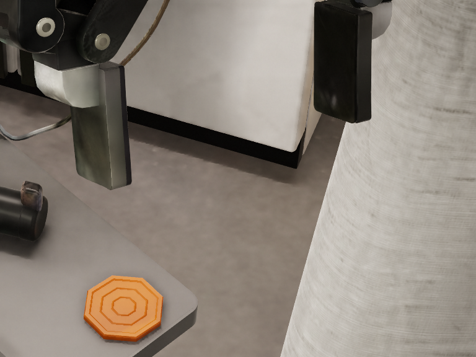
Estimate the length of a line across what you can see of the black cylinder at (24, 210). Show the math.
True size ≈ 5.1 cm
Edges: (24, 180), (24, 239)
Apparent size = 239 - 180 = 59 px
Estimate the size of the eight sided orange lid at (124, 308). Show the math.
True size ≈ 6.3 cm
Edges: (85, 305), (161, 311)
Apparent size = sqrt((161 - 85)^2 + (311 - 305)^2) = 76 px
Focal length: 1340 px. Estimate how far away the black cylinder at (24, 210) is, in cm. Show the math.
Distance from the camera = focal length * true size / apparent size = 1340 * 5.1 / 59 = 115.8 cm
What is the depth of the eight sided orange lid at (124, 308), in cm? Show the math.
Distance from the camera = focal length * true size / apparent size = 1340 * 6.3 / 76 = 111.1 cm
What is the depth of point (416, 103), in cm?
53.3
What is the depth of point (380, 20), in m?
0.431
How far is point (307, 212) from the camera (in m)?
2.345
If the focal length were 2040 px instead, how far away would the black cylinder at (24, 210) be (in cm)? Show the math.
Distance from the camera = focal length * true size / apparent size = 2040 * 5.1 / 59 = 176.3 cm
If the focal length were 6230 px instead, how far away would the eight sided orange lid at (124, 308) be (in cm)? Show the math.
Distance from the camera = focal length * true size / apparent size = 6230 * 6.3 / 76 = 516.4 cm
